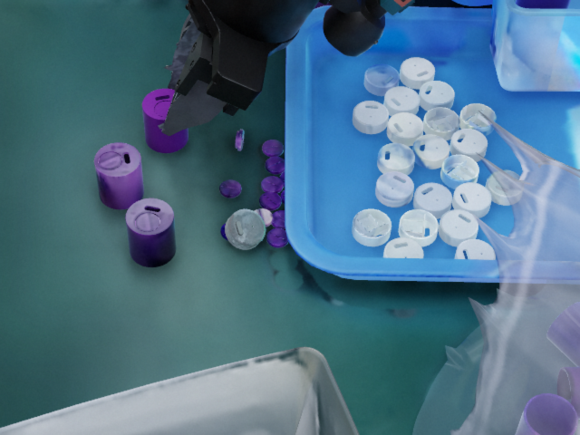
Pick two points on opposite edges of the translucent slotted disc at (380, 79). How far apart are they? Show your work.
Physical span ≈ 2.3 cm
Edge pixels: (364, 79), (399, 79)
Span in pixels = 399 - 364 = 35 px
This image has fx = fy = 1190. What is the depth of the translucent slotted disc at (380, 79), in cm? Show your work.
Depth = focal length × physical span / span in pixels = 1190 × 2.3 / 35 = 78.2 cm
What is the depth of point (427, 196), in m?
0.71
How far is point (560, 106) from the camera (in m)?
0.78
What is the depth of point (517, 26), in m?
0.74
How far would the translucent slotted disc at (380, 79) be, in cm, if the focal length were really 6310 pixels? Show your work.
Depth = focal length × physical span / span in pixels = 6310 × 2.3 / 35 = 414.7 cm
